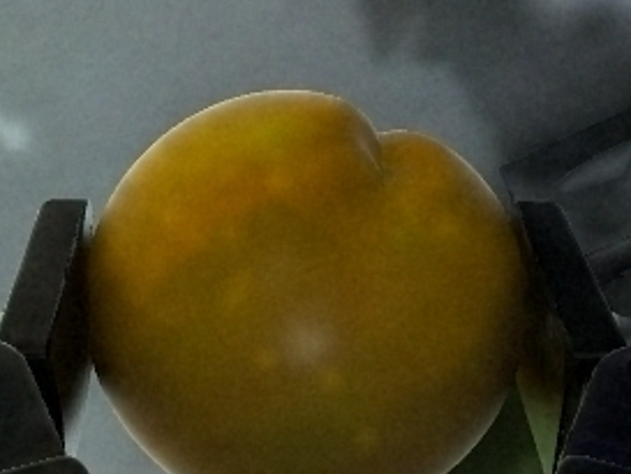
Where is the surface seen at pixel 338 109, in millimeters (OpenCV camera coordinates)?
(3, -17, 155)

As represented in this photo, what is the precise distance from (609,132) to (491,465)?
7.6 centimetres

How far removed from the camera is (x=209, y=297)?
0.14 meters

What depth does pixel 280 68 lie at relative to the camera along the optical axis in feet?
0.81

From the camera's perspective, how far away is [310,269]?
13.7cm

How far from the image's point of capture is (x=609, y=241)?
21.7 centimetres

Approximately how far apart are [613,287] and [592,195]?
28 mm

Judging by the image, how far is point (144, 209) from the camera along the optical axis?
146 mm

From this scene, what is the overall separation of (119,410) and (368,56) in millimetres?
118

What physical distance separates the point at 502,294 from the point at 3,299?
0.500 feet

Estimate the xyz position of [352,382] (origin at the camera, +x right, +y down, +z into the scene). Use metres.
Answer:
(0.004, 0.017, 0.138)

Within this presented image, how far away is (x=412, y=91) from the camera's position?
25.2 cm

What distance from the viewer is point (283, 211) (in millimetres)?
139

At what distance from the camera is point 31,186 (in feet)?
0.84

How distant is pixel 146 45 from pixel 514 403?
0.10 metres

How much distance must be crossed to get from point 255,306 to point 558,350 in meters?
0.04

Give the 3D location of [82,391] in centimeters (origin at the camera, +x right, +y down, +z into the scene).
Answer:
(-3.0, 2.0, 14.8)

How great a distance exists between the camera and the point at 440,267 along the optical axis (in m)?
0.14
